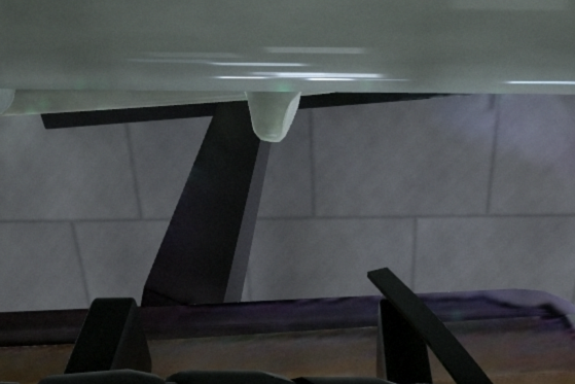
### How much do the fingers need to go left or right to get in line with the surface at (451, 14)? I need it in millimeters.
31 mm to the right

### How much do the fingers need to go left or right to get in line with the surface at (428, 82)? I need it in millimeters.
28 mm to the right

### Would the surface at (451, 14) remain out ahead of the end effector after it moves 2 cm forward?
No

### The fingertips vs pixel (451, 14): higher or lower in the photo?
Lower

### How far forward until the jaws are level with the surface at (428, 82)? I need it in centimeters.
0.9 cm

